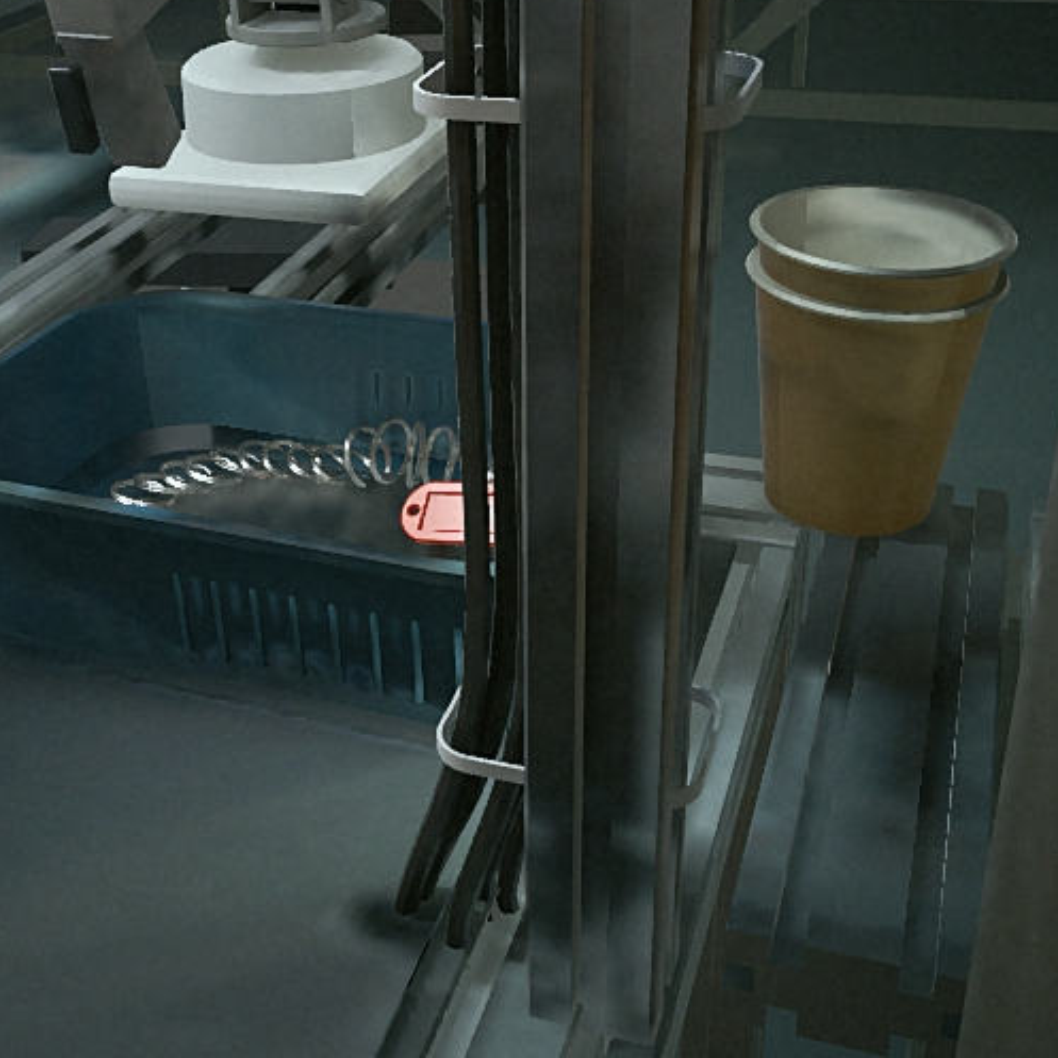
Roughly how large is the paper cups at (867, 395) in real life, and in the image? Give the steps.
Actual span ≈ 12.4 cm
Edge pixels: (854, 536), (887, 185)
Span in pixels = sqrt((887 - 854)^2 + (536 - 185)^2) = 353 px
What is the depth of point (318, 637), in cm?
45.0
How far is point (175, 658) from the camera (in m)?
0.479
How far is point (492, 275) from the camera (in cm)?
31.7
